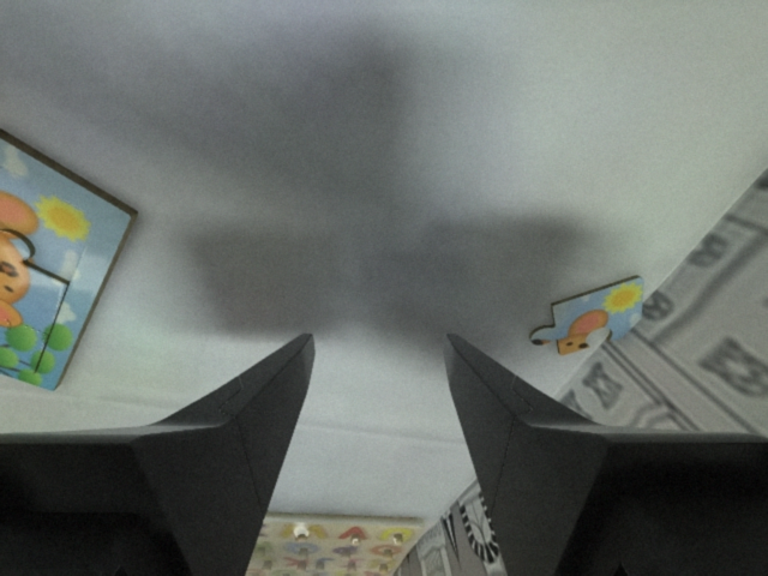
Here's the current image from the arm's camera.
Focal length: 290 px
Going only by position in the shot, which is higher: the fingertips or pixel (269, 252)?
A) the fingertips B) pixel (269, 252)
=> B
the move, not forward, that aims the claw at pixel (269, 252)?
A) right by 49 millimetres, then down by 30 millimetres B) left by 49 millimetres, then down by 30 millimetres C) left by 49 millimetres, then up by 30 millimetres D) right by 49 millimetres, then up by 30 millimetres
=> C
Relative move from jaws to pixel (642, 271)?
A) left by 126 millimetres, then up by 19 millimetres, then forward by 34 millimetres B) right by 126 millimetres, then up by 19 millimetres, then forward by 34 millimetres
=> B
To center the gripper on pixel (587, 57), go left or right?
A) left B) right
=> B
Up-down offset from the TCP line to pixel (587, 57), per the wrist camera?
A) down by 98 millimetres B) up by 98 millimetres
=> B
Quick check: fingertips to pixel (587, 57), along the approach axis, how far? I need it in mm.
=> 16 millimetres.
